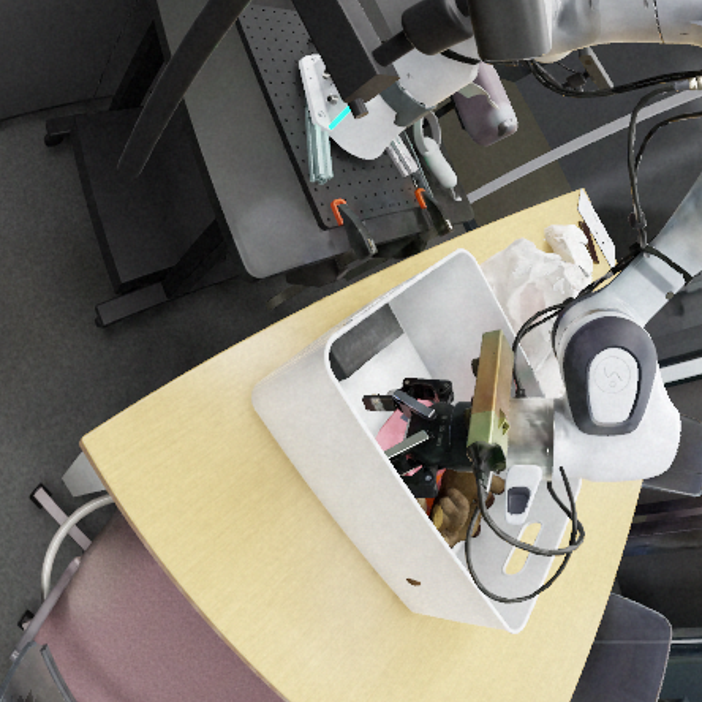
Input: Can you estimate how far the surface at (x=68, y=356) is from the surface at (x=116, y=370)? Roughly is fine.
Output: approx. 16 cm
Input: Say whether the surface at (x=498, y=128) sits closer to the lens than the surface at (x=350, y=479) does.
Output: no
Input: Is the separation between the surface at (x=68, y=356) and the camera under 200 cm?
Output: yes
